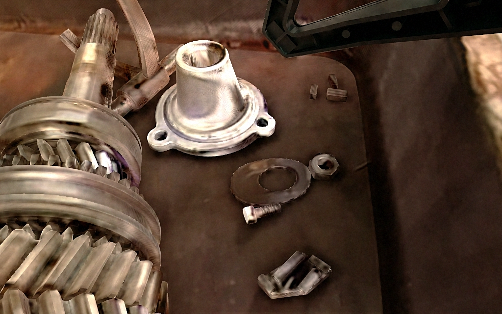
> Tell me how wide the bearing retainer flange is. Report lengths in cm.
7.7
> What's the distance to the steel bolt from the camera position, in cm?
21.4
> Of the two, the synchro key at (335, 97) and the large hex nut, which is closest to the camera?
large hex nut
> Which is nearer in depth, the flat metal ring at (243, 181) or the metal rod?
flat metal ring
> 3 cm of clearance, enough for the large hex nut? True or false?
true
